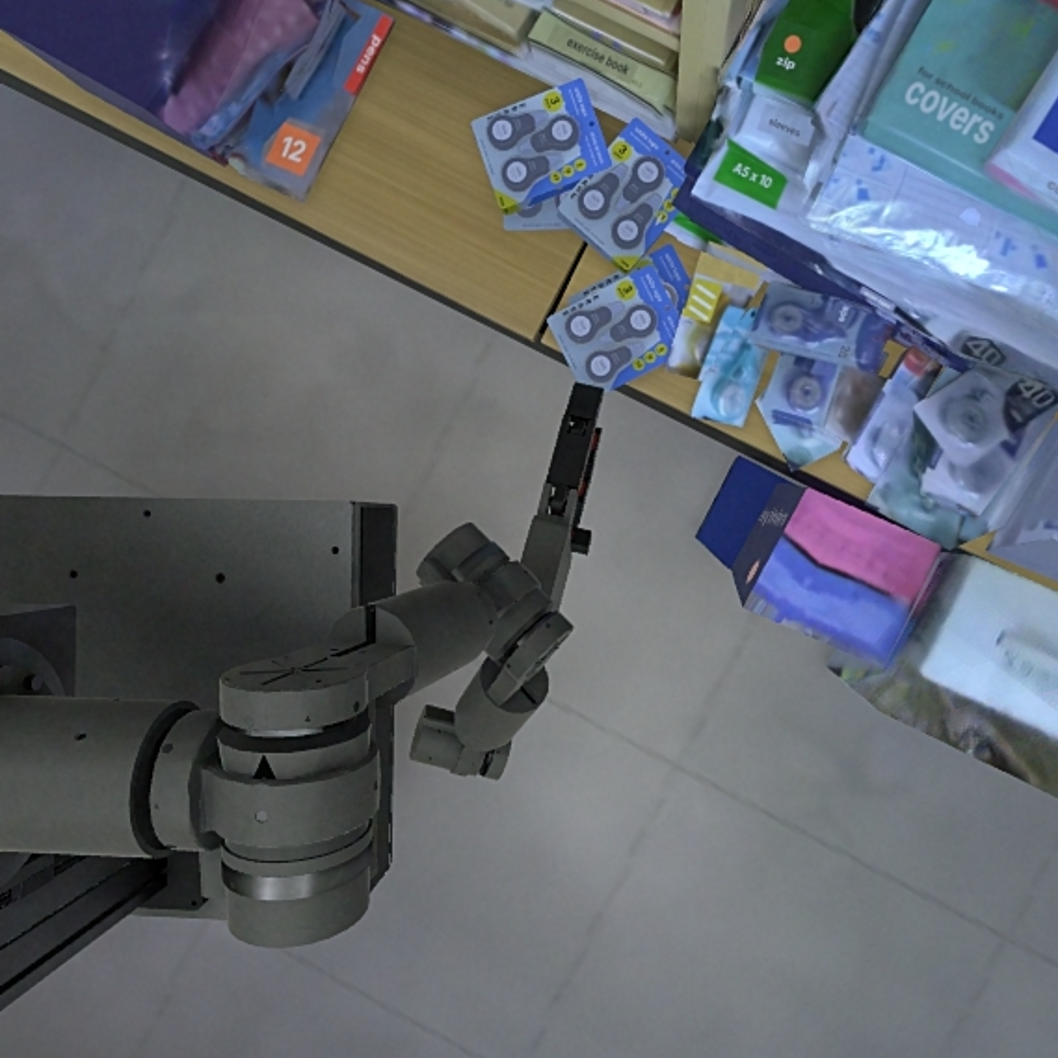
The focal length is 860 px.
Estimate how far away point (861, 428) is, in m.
1.114
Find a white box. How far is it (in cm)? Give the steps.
Location: (1001, 690)
Edges: (950, 745), (1031, 580)
Size in the image = √((1031 - 950)² + (745 - 580)²) = 184 px
Physical size ≈ 23.0 cm
Distance = focal length · physical size / size in the image = 860 · 23.0 / 184 = 107.5 cm
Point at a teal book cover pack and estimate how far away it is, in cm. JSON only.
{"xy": [925, 116], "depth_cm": 90.1}
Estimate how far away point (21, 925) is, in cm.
75.5
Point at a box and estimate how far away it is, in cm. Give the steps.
Location: (809, 536)
Edges: (803, 633), (857, 509)
Size in the image = √((857 - 803)² + (633 - 509)²) = 135 px
Physical size ≈ 17.7 cm
Distance = focal length · physical size / size in the image = 860 · 17.7 / 135 = 112.8 cm
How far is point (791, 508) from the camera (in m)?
1.156
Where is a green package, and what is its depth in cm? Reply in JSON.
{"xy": [802, 56], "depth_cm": 94.5}
